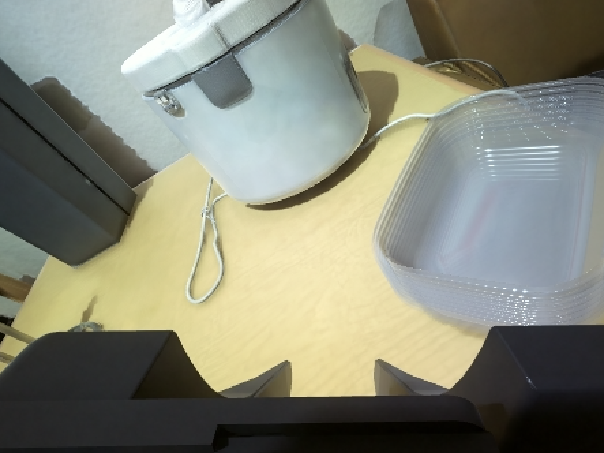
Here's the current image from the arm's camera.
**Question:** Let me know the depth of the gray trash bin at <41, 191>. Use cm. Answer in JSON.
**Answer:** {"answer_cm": 62.6}

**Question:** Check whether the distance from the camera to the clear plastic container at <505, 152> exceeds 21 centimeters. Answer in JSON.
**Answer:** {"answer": true}

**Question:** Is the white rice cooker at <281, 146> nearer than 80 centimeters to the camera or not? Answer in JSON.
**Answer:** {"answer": true}

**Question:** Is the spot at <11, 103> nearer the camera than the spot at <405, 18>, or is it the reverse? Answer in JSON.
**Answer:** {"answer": "spot at <11, 103>"}

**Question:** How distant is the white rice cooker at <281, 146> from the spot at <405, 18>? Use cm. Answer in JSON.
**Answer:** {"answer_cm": 65.3}

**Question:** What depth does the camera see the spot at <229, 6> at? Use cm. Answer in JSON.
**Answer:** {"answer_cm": 34.1}

